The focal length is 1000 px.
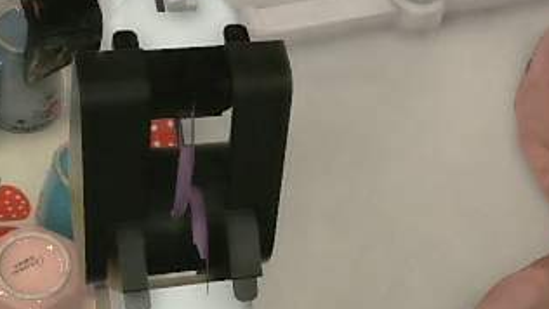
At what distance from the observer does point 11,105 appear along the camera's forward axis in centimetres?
76.0

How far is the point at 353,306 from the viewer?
0.761m

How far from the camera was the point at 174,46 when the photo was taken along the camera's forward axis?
0.424m

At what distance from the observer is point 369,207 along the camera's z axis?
0.817m

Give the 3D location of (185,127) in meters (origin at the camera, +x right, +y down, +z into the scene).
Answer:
(-0.075, -0.022, 0.829)

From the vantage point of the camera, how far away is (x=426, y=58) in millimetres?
925

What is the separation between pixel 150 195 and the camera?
0.451 m

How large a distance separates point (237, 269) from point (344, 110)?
1.410 feet

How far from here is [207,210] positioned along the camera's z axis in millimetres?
457

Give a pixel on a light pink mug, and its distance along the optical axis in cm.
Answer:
[19,294], 58.8 cm

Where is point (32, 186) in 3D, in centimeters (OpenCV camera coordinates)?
(-18.8, 2.5, 76.4)

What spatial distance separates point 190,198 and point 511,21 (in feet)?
1.982

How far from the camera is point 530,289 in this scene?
72.4 cm
